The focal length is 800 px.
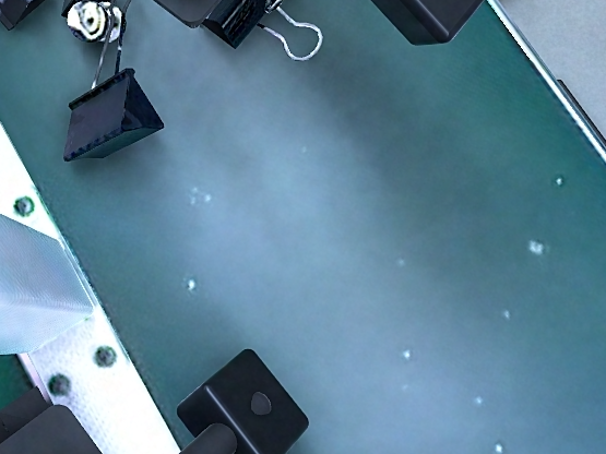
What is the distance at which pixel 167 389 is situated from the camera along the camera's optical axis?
0.387 metres

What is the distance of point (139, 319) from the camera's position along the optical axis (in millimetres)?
391

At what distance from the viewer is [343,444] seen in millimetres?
388

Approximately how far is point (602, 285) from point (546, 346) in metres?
0.041

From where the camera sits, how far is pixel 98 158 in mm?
400

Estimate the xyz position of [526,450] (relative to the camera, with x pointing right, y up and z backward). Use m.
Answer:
(0.103, -0.102, -0.391)

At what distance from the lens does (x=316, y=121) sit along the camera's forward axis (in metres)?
0.408

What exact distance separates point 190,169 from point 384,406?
0.148m

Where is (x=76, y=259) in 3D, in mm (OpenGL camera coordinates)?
(-112, -16, -393)

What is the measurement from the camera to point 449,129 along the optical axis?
1.346 ft

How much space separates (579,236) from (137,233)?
0.217m

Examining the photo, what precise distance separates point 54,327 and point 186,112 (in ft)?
0.412

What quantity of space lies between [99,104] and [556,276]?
0.771 ft

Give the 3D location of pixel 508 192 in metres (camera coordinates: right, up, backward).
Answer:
(0.101, 0.018, -0.407)

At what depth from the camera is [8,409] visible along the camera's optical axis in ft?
1.034

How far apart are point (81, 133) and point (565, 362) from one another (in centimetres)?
25.4

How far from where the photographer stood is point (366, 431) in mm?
389

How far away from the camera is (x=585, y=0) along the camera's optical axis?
1008 millimetres
